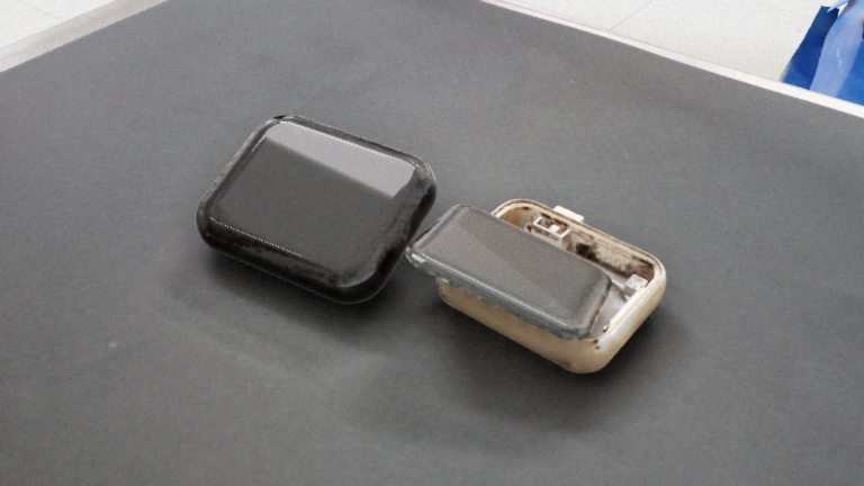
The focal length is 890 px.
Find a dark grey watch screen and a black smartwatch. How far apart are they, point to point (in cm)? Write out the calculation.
Dark grey watch screen: pixel (509, 272), depth ≈ 16.8 cm
Black smartwatch: pixel (340, 218), depth ≈ 17.9 cm
Gap in the image plane ≈ 3.5 cm
Depth gap = 17.9 - 16.8 = 1.1 cm
Distance = √(gap in the image plane² + depth gap²) = √(3.5² + 1.1²) = 3.7 cm
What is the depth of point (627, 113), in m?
0.247
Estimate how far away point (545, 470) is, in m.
0.151
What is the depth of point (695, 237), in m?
0.204
